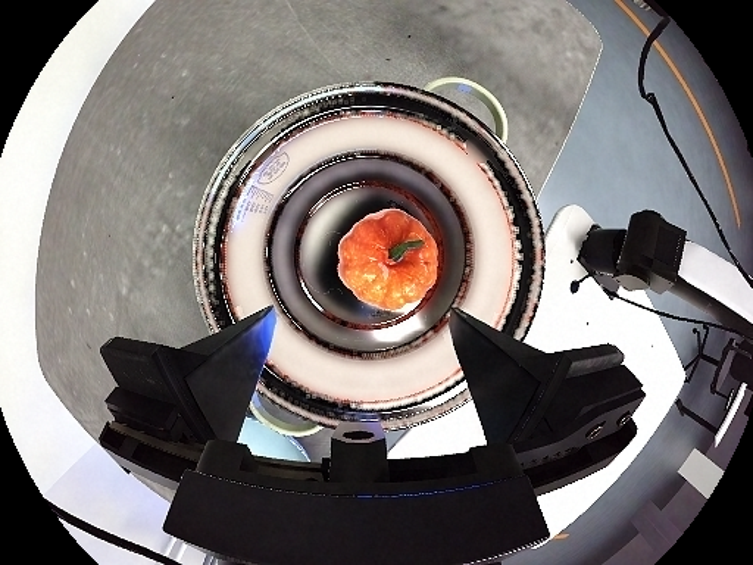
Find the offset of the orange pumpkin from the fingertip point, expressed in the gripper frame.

Should be 17 mm right, 21 mm up and 66 mm forward.

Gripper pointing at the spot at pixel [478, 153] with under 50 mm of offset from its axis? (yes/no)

no

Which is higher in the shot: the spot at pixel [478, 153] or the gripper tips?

In the shot, the spot at pixel [478, 153] appears higher than the gripper tips.

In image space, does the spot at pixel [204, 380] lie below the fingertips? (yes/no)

Yes.

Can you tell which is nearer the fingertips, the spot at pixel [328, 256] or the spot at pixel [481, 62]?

Pretty sure it's the spot at pixel [328, 256].

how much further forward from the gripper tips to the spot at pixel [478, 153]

Approximately 58 mm.

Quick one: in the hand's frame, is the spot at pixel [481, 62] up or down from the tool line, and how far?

The up/down offset of the spot at pixel [481, 62] from the tool axis, in the gripper frame, is 225 mm up.

